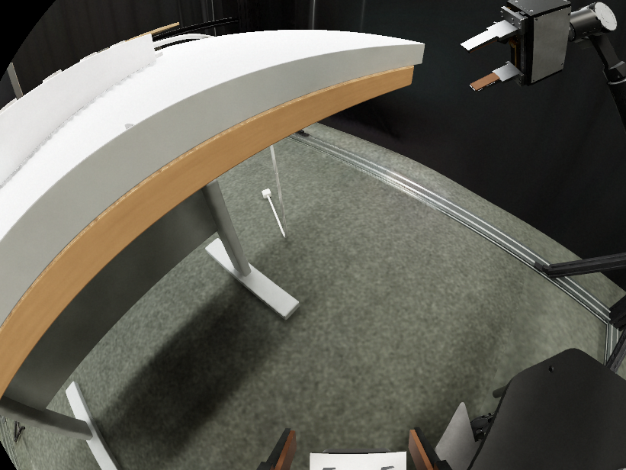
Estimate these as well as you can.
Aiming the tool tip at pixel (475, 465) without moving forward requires 16.1 cm right and 13.5 cm down.
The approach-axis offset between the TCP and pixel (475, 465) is 11.6 cm.
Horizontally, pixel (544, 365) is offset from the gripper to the right.
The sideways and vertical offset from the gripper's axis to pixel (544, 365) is 31.2 cm right and 3.2 cm down.
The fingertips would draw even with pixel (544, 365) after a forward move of 18.6 cm.
